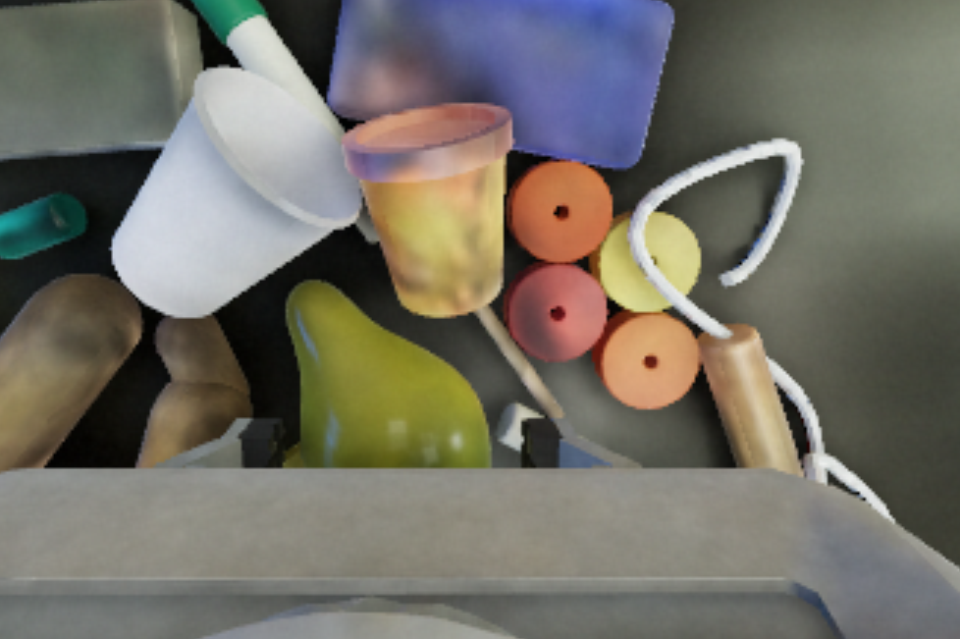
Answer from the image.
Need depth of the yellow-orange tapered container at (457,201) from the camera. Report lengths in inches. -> 5.7
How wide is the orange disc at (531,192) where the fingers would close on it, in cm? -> 3.7
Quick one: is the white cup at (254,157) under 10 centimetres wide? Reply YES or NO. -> YES
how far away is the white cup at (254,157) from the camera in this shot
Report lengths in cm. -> 18.1
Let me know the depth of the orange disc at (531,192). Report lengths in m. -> 0.187
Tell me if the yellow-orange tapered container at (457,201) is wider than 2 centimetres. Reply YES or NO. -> YES
